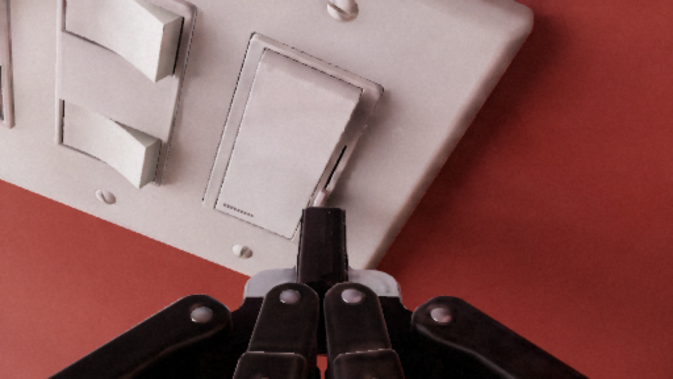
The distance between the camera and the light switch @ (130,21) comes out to 162 mm.
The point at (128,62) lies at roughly 172 mm from the camera.
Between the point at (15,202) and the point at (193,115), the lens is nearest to the point at (193,115).
